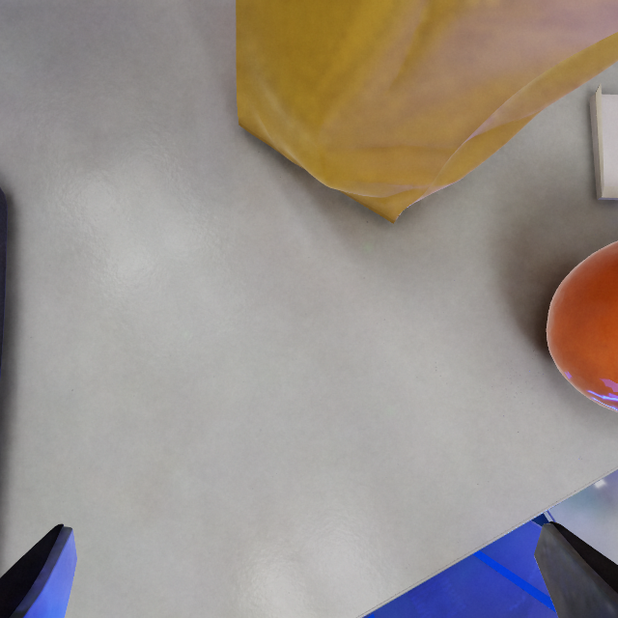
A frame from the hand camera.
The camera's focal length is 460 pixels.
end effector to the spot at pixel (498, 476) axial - 0.103 m.
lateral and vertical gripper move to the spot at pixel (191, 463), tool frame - Left by 0.040 m / down by 0.079 m.
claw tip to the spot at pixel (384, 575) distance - 0.156 m.
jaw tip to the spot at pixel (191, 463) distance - 0.138 m.
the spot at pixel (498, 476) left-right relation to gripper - Right.
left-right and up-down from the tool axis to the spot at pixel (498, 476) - Right by 0.105 m / down by 0.084 m.
